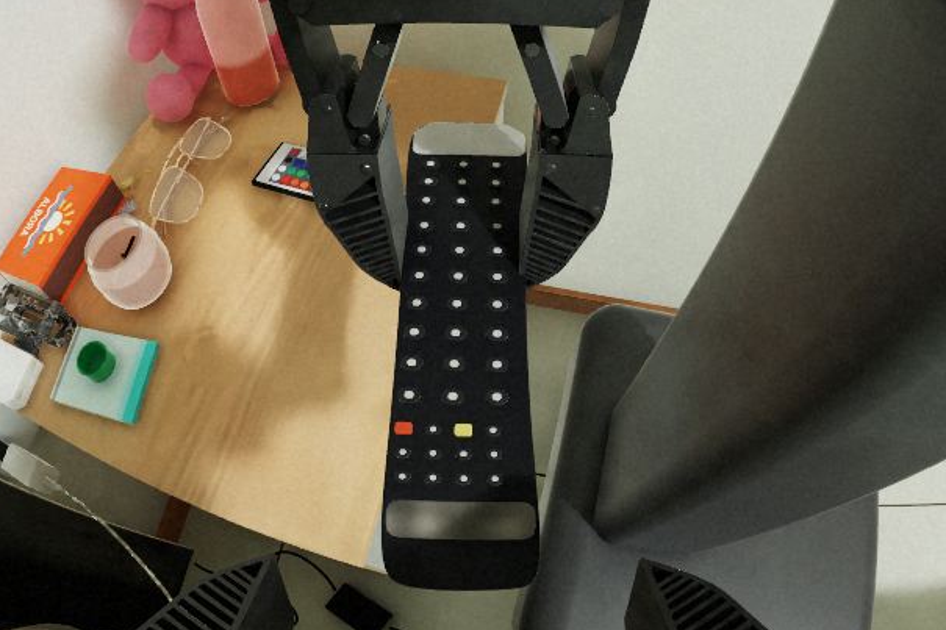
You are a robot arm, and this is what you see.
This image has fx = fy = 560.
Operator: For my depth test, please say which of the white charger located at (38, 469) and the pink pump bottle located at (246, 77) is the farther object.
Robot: the pink pump bottle
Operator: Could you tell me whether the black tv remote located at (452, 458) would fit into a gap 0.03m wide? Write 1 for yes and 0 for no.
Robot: 0
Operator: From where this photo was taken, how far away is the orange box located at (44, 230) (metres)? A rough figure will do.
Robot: 0.40m
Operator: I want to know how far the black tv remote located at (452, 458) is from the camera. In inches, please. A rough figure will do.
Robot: 6in
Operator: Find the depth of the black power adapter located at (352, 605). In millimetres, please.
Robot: 658mm
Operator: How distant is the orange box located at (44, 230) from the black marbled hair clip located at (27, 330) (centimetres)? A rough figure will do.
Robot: 10cm
